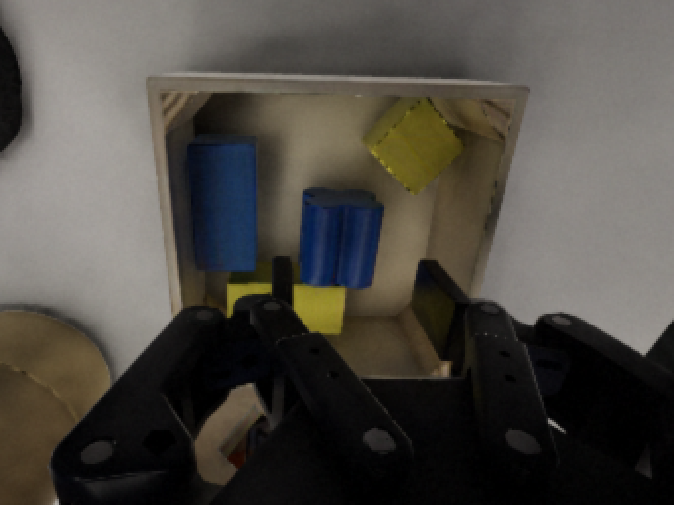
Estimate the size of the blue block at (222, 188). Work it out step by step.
Physical span ~ 6.3 cm
Endpoints: (222, 134), (222, 272)
Span in pixels = 272 - 134 = 138 px
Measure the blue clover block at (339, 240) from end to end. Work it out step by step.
Physical span ~ 4.4 cm
Endpoints: (337, 283), (343, 191)
Span in pixels = sqrt((343 - 337)**2 + (283 - 191)**2) = 92 px
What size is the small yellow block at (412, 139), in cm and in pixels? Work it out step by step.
Physical span ~ 3.6 cm
Endpoints: (386, 113), (443, 170)
Span in pixels = sqrt((443 - 386)**2 + (170 - 113)**2) = 81 px
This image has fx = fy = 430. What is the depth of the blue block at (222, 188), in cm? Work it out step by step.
Distance = focal length * physical span / span in pixels = 430 * 6.3 / 138 = 19.6 cm
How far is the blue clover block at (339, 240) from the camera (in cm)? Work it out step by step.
Distance = focal length * physical span / span in pixels = 430 * 4.4 / 92 = 20.6 cm
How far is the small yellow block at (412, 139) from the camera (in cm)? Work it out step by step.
Distance = focal length * physical span / span in pixels = 430 * 3.6 / 81 = 19.1 cm
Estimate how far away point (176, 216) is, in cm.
17.1
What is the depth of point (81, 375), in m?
0.24
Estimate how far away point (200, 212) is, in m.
0.20
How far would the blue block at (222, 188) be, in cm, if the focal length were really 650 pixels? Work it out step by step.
Distance = focal length * physical span / span in pixels = 650 * 6.3 / 138 = 29.7 cm
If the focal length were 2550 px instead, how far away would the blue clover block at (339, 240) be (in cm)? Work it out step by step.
Distance = focal length * physical span / span in pixels = 2550 * 4.4 / 92 = 122.0 cm
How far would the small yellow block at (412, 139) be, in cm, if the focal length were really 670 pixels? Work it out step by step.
Distance = focal length * physical span / span in pixels = 670 * 3.6 / 81 = 29.8 cm
